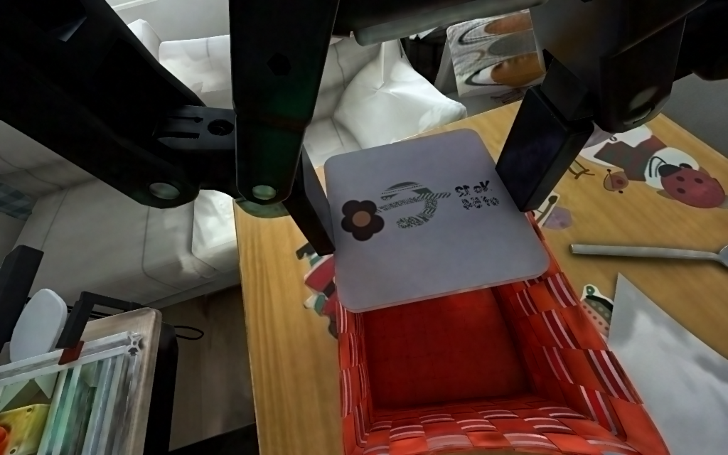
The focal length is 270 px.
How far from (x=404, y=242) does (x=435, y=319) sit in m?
0.155

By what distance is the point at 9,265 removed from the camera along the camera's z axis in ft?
1.847

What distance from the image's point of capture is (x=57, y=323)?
52.5cm

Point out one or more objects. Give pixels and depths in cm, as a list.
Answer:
- checked cushion (20,204): 112.9 cm
- rounded square block (446,180): 10.6 cm
- steel spoon (697,254): 22.0 cm

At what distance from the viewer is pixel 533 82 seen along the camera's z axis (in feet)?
3.468

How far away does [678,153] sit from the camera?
0.927ft

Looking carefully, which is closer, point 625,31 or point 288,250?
point 625,31

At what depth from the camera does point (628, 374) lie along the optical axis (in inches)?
7.60

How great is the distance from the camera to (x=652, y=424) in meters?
0.111

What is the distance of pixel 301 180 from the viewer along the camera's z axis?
7.0 cm

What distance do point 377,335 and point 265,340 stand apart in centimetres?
9.7

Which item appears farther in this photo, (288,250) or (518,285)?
(288,250)

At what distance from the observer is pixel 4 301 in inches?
21.08

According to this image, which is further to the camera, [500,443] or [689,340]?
[689,340]

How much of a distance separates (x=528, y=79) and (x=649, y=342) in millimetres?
1142

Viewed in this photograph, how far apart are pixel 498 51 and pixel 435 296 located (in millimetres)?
1233

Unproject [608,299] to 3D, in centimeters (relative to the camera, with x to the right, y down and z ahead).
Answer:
(20.1, 5.9, 22.0)

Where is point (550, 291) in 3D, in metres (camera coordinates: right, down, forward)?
(0.113, 0.038, 0.162)
